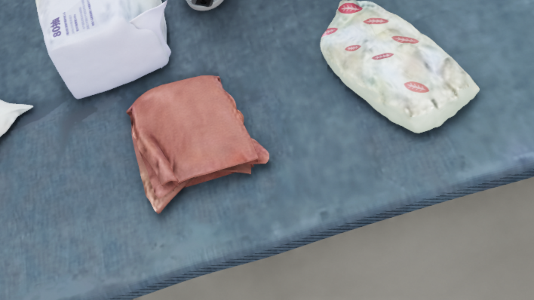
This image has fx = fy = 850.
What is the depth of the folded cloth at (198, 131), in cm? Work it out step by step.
Physical size ≈ 11.2 cm
Edge pixels: (137, 158), (241, 113)
Apparent size = √((241 − 137)² + (158 − 113)²) = 113 px
Depth = focal length × physical size / apparent size = 850 × 11.2 / 113 = 84.2 cm
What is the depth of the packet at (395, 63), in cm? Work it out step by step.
Physical size ≈ 8.0 cm
Edge pixels: (365, 100), (420, 33)
Apparent size = √((420 − 365)² + (100 − 33)²) = 87 px
Depth = focal length × physical size / apparent size = 850 × 8.0 / 87 = 78.2 cm
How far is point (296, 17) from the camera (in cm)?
87.3
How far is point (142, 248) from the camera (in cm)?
77.7
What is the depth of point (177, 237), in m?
0.772
